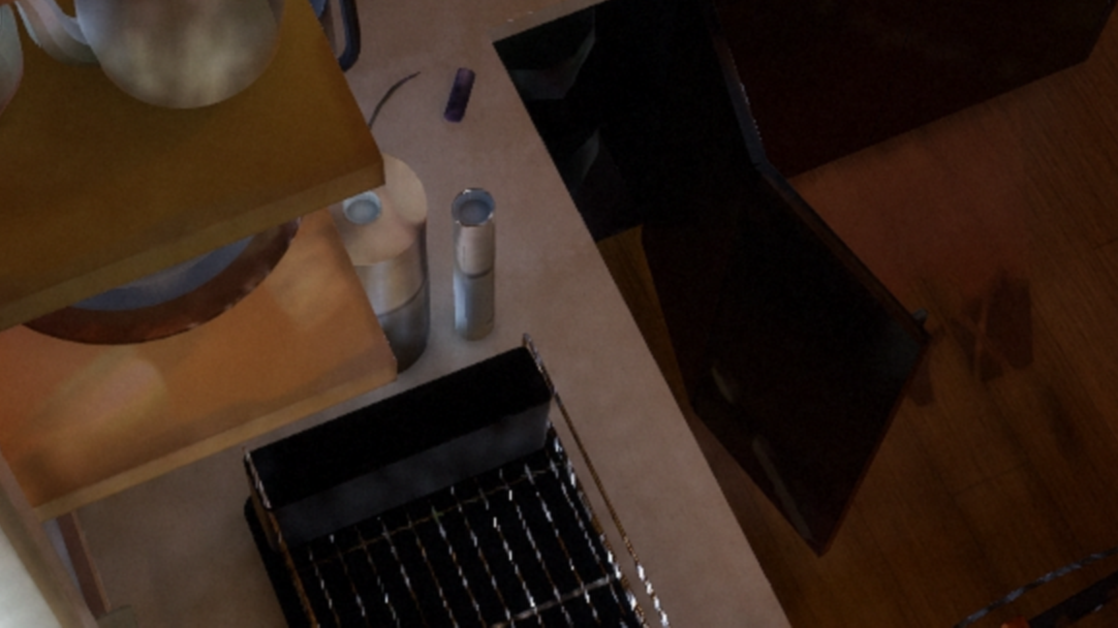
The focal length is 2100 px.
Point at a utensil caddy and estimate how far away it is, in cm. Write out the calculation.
Pixel: (481, 413)
Edge pixels: (254, 506), (549, 388)
Span in pixels = √((549 - 254)² + (506 - 388)²) = 318 px
True span ≈ 31.2 cm
Distance from the camera = focal length · true span / span in pixels = 2100 · 31.2 / 318 = 206.0 cm
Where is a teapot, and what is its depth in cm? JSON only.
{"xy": [190, 33], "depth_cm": 128.8}
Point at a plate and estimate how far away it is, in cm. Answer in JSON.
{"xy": [84, 328], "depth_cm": 161.3}
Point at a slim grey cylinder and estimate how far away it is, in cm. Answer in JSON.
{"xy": [471, 301], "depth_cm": 217.8}
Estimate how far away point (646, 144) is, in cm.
306.9
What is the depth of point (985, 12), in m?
3.045
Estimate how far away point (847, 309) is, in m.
2.418
